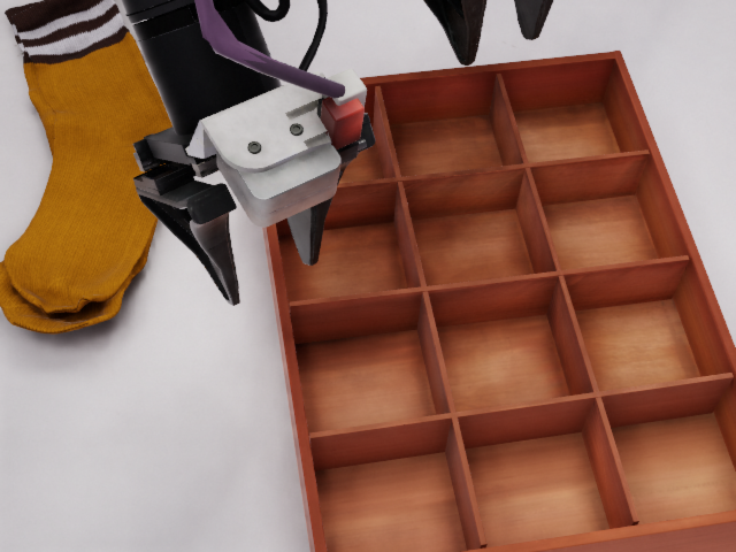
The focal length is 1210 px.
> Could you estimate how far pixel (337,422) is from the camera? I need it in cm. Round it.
72 cm
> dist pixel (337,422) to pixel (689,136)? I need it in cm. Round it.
34 cm
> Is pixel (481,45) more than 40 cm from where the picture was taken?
Yes
